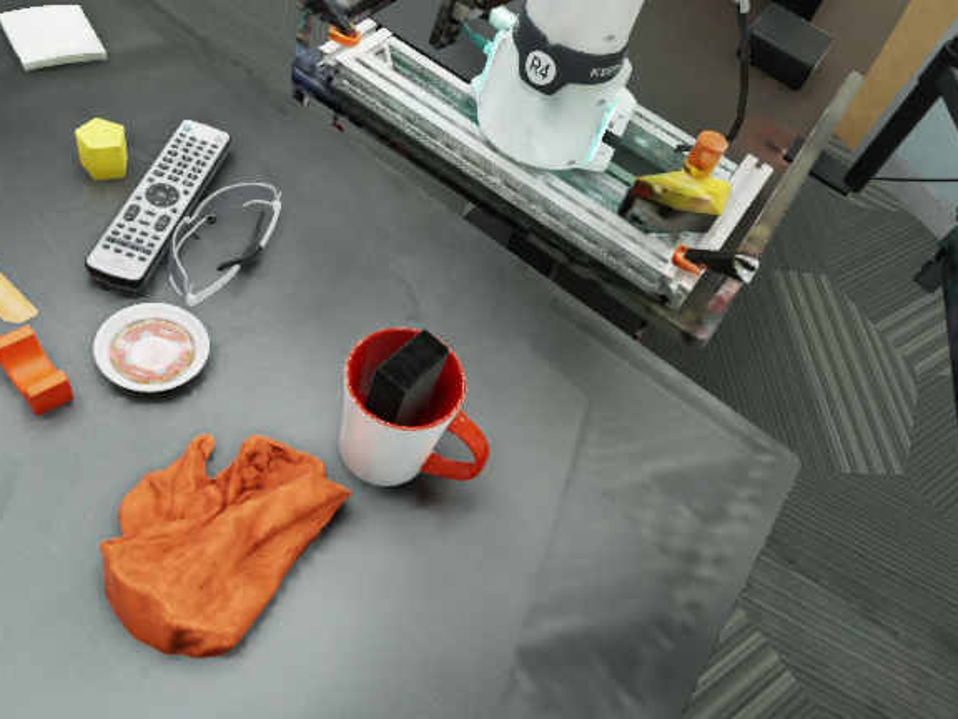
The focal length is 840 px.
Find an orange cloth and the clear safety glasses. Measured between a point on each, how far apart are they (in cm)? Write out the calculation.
Orange cloth: pixel (177, 525), depth ≈ 59.5 cm
Clear safety glasses: pixel (213, 207), depth ≈ 78.5 cm
Offset in the image plane ≈ 26.4 cm
Depth offset = 78.5 - 59.5 = 19.0 cm
Total distance = √(offset in the image plane² + depth offset²) = √(26.4² + 19.0²) = 32.5 cm
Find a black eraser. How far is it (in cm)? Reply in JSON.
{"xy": [403, 401], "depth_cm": 59.2}
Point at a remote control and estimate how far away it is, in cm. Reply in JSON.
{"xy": [117, 255], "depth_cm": 71.1}
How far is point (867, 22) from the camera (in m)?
1.444
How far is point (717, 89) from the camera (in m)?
1.201
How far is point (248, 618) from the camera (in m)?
0.582
